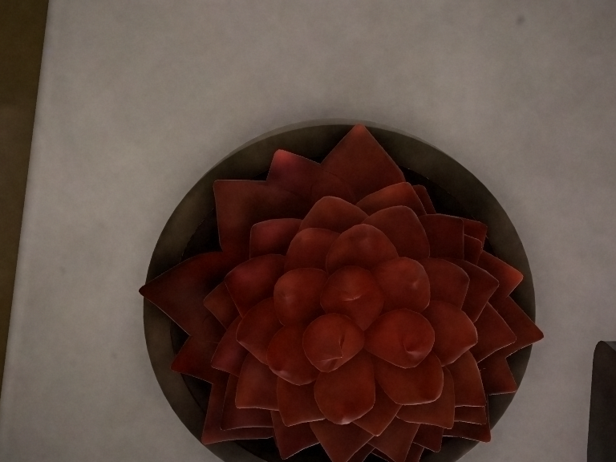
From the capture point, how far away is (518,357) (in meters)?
0.131

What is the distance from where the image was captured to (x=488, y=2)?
17.0 cm

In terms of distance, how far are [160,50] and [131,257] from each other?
0.045 m

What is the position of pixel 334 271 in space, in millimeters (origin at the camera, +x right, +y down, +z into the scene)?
(4, 6, 115)

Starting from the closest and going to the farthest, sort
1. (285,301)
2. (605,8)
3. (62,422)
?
(285,301)
(605,8)
(62,422)

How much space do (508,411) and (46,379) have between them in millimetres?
105

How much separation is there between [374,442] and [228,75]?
84mm

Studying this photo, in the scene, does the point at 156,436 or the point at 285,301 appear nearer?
the point at 285,301

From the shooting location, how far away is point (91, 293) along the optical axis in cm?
18.3

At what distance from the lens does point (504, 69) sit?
6.79 inches

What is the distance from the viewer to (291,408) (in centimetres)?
11.8

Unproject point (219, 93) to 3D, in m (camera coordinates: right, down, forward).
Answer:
(-0.018, -0.029, 0.174)

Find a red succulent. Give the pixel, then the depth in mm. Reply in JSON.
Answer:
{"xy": [322, 298], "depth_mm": 114}

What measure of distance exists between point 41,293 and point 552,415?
0.118 meters

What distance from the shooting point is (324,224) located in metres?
0.117

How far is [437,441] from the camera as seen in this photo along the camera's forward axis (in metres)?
0.126

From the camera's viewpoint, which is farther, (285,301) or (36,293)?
(36,293)

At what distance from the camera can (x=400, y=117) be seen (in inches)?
6.88
